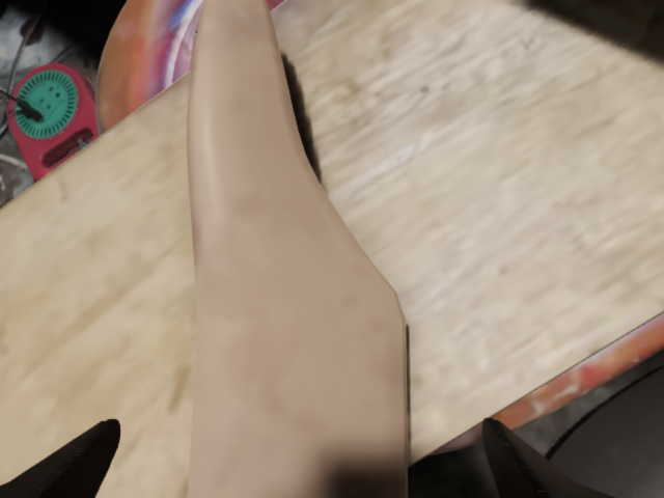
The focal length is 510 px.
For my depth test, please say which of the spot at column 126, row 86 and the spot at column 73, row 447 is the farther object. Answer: The spot at column 126, row 86.
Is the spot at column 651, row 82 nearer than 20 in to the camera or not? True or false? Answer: True.
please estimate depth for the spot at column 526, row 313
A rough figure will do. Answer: 7 in.
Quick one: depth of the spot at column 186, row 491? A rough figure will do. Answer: 7 in.
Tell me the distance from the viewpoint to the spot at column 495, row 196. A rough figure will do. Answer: 7 in.
